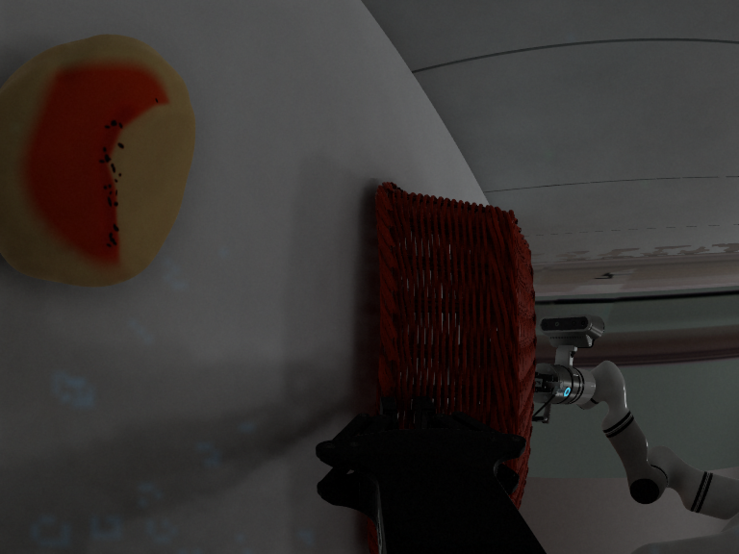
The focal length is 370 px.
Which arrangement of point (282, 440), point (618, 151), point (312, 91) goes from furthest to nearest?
point (618, 151) → point (312, 91) → point (282, 440)

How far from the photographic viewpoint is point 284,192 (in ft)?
0.568

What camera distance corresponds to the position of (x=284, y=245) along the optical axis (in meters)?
0.172

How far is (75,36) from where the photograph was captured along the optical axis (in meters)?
0.075

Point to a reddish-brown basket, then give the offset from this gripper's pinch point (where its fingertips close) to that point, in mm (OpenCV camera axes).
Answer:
(487, 272), offset (50, -81, 5)

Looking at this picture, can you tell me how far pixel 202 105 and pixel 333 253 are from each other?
0.110m

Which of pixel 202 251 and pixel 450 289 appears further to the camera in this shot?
pixel 450 289

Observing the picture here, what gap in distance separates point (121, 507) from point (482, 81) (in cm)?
45.8

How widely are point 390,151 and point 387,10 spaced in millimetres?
138

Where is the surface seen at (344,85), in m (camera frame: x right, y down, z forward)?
(-0.017, -0.130, 0.229)

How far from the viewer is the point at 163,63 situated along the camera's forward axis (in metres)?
0.061

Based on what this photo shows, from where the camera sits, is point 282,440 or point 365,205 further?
point 365,205

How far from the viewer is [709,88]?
27.2cm

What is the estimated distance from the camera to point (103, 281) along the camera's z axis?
6.5 cm

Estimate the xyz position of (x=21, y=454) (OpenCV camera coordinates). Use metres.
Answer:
(-0.095, 0.048, 0.061)

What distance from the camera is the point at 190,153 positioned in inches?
3.35

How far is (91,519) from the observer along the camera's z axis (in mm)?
75

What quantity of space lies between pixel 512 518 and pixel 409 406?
12.3cm

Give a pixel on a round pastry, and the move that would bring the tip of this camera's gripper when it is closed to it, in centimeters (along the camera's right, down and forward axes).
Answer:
(74, 119), offset (-6.9, -10.5, -16.6)
